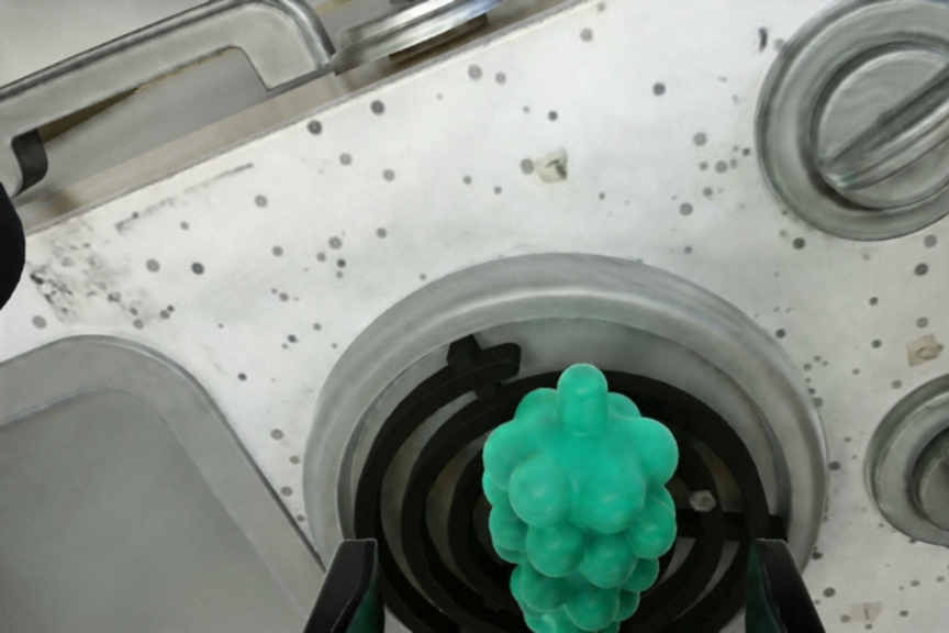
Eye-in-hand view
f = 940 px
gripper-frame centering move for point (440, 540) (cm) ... 3.3 to the left and 3.2 down
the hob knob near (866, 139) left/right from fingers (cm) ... 6.1 to the right
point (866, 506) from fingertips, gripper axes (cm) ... 8.0 to the right, 2.3 down and 5.7 forward
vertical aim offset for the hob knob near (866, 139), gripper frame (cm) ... 7.8 up
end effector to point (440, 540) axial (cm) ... 5.4
